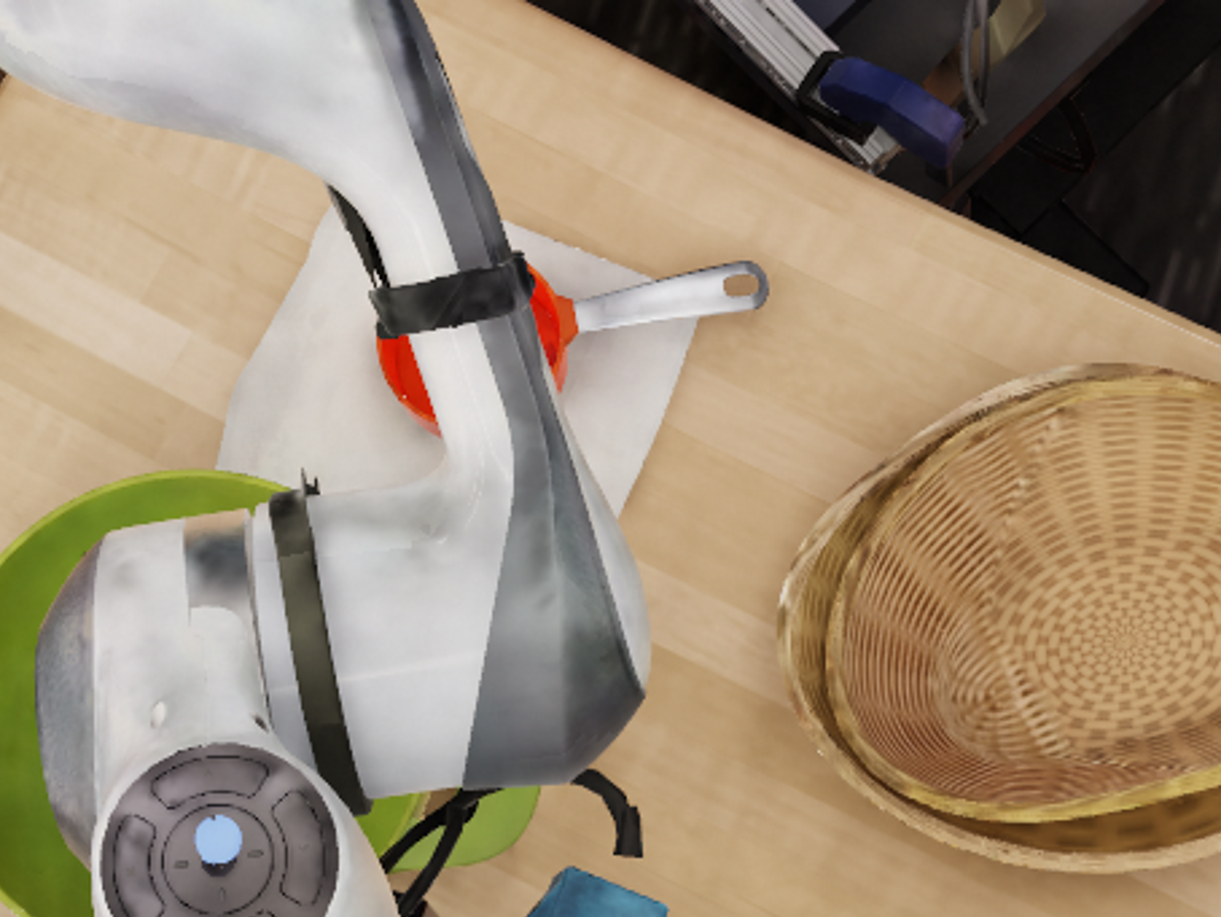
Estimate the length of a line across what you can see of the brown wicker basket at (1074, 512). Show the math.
Real span ≈ 16.4 cm
Edges: (1062, 387), (1165, 801)
Span in the image = √((1165 - 1062)² + (801 - 387)²) = 427 px
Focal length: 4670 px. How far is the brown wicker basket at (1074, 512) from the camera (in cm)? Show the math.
Distance from the camera = focal length × real span / span in the image = 4670 × 16.4 / 427 = 179.4 cm
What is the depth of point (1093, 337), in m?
1.818
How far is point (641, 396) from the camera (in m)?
1.820
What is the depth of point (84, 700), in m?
1.399
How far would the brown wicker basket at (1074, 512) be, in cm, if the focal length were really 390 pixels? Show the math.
Distance from the camera = focal length × real span / span in the image = 390 × 16.4 / 427 = 15.0 cm
